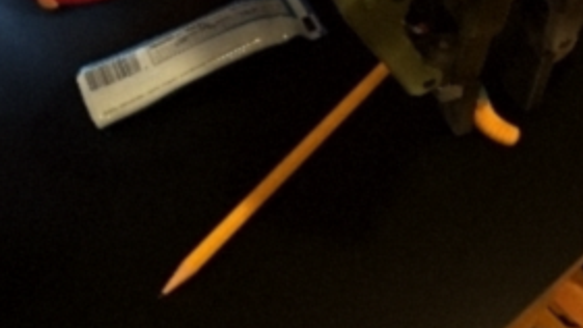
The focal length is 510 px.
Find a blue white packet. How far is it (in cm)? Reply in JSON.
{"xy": [235, 36], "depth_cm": 26.6}
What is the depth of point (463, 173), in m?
0.227
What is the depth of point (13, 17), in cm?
31.6
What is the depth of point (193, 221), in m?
0.227
